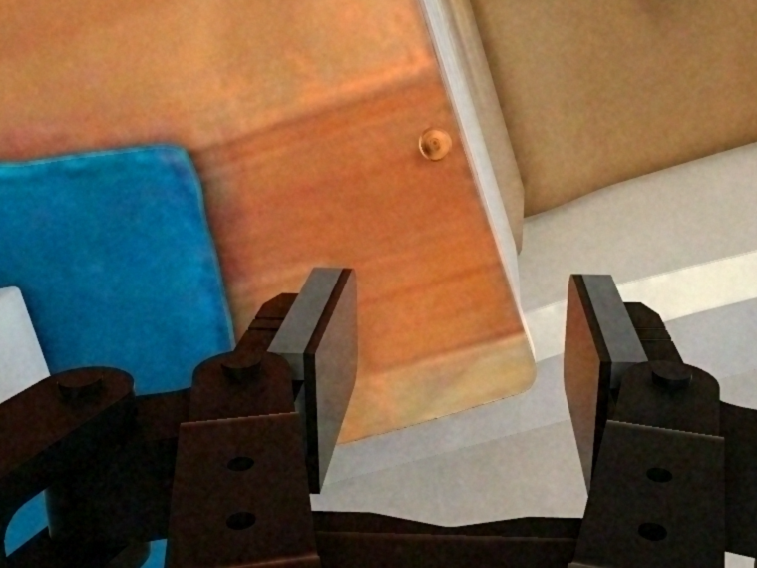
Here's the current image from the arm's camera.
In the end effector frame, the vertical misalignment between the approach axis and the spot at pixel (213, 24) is 4.8 cm up.
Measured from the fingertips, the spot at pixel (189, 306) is 7.0 cm away.
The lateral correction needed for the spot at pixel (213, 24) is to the left.
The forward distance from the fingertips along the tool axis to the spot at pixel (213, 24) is 4.4 cm.
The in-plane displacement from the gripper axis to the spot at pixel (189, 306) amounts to 5.9 cm left and 1.1 cm down.
